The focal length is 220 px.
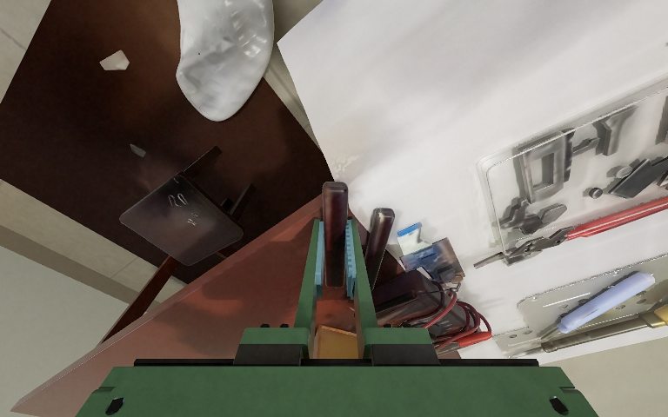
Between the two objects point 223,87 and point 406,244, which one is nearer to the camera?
point 406,244

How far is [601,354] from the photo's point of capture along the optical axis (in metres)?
0.360

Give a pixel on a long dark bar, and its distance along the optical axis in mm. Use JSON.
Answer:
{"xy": [338, 189], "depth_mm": 134}

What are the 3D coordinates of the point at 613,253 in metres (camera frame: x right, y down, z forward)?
(0.232, 0.037, 0.186)

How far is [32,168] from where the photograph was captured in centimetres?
94.5

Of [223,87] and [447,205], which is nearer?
[447,205]

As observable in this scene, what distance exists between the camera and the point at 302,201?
1.043 meters

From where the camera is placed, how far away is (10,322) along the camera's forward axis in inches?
40.34

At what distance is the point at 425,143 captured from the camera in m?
0.132

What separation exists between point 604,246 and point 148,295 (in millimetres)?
936

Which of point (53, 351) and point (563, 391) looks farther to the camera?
point (53, 351)

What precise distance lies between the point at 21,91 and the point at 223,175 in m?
0.691

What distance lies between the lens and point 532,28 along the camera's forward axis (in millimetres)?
112

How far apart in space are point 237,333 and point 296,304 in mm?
97

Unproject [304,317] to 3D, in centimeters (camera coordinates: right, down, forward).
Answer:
(-1.3, 4.8, 9.9)

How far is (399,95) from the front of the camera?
0.464 feet

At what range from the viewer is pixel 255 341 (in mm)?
85

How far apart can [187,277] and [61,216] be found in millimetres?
644
